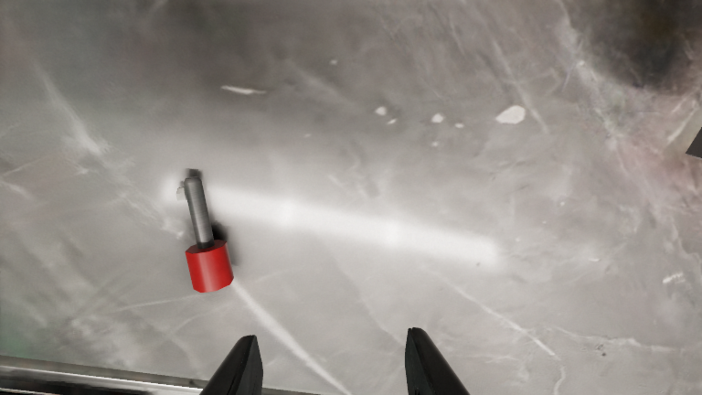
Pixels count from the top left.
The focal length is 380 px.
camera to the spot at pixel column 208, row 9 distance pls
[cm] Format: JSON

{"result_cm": 15.7}

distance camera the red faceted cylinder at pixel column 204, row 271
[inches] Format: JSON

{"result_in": 7.0}

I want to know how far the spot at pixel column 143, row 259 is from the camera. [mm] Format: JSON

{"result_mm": 194}

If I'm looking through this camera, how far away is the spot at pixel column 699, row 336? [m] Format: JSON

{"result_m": 0.244}

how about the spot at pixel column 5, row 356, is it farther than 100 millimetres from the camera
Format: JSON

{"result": true}

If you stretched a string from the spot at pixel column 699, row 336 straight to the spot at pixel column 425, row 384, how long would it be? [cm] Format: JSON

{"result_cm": 27.0}

